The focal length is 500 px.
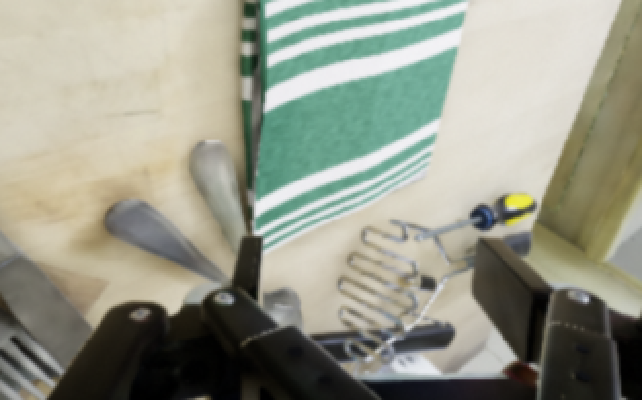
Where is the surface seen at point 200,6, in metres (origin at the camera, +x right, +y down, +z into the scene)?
(-0.051, -0.083, 0.200)

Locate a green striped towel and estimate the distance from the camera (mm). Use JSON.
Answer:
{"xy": [311, 129], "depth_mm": 262}

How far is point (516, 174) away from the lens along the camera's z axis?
0.50m

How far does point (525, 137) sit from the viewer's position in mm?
470

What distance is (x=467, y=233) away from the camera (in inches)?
19.73

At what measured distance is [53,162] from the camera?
0.20m

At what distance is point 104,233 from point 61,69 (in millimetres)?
84

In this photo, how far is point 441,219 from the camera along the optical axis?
0.45m

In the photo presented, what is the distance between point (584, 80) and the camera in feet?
1.60

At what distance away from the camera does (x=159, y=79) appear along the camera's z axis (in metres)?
0.21

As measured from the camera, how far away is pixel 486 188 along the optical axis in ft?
1.56

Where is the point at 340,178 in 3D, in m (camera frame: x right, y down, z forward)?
(0.011, -0.016, 0.301)

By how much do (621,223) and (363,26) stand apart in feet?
2.83

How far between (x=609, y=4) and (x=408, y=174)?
0.845 ft
